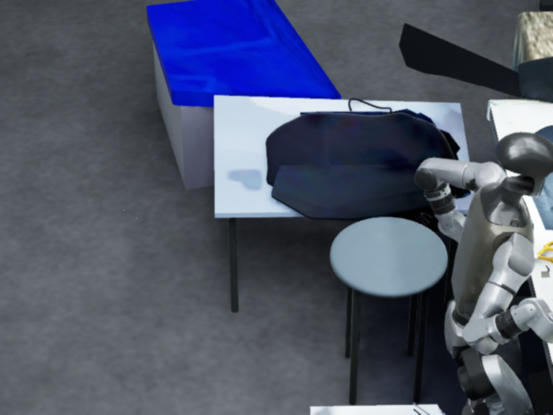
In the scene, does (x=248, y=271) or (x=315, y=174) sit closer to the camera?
(x=315, y=174)

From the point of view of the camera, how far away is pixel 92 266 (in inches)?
192.14

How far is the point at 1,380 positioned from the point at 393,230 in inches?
50.41

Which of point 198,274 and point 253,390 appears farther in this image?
point 198,274

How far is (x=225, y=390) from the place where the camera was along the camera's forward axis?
4.452 m

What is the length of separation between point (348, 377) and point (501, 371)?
992 millimetres

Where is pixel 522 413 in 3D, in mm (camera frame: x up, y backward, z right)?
(-501, -3618, 600)

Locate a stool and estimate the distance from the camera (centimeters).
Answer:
(376, 266), 412.0 centimeters

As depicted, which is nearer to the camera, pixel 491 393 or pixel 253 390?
pixel 491 393

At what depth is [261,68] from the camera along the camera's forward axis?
5.029 m

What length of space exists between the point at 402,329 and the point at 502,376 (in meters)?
1.098

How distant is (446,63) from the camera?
479.4cm

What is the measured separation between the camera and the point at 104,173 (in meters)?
5.258

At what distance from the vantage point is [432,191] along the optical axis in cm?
367.1

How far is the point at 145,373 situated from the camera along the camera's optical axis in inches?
177.54

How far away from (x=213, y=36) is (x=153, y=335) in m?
1.150

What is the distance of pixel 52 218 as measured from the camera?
16.633ft

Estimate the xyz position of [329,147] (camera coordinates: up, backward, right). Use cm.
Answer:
(18.5, -457.1, 16.3)
